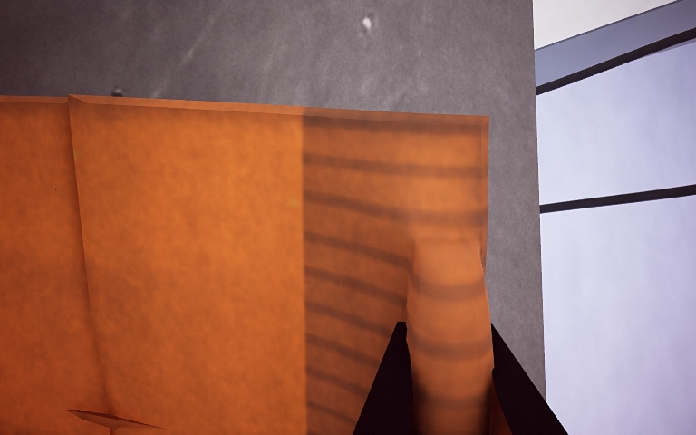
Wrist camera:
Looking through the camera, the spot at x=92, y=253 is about 165 millimetres away.
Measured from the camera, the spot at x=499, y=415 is 111 millimetres away.
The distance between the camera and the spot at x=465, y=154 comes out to 129 millimetres.
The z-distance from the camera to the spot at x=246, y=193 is 148 millimetres.
